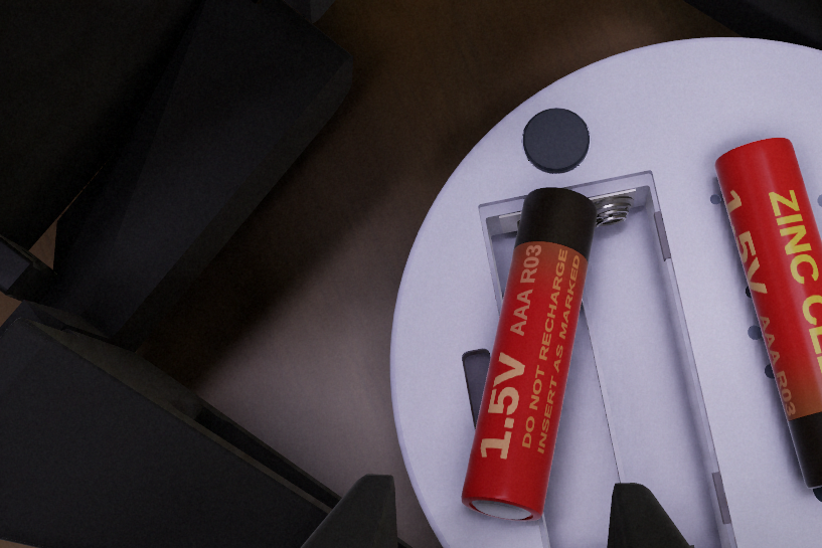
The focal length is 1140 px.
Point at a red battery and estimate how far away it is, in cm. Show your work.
Position in the image: (518, 469)
Endpoints: (499, 518), (565, 189)
Span in the image = √((565 - 499)² + (518 - 189)²) = 336 px
Physical span ≈ 4.4 cm
Depth = focal length · physical span / span in the image = 1140 · 4.4 / 336 = 14.9 cm
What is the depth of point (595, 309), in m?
0.163
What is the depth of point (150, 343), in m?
0.195
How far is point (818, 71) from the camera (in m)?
0.155
